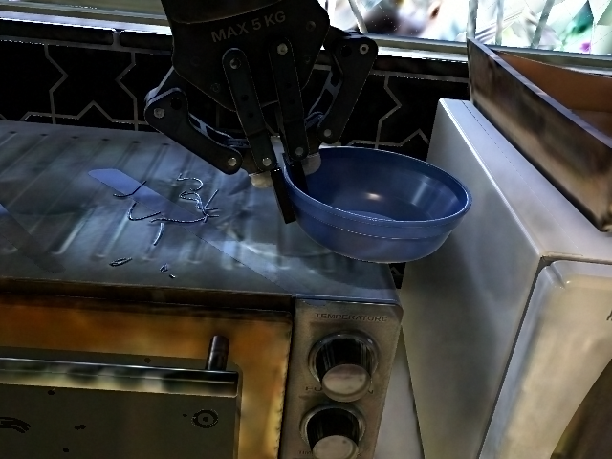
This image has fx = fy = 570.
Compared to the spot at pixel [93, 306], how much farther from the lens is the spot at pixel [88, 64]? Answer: 0.377 m
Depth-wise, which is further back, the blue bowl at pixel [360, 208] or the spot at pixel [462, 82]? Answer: the spot at pixel [462, 82]
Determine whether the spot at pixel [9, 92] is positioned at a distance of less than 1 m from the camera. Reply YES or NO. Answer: YES
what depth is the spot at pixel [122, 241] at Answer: 0.395 m
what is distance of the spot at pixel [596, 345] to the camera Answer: 0.321 m
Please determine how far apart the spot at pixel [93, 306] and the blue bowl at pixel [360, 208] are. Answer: 0.188 m
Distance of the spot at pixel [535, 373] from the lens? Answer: 0.331 m
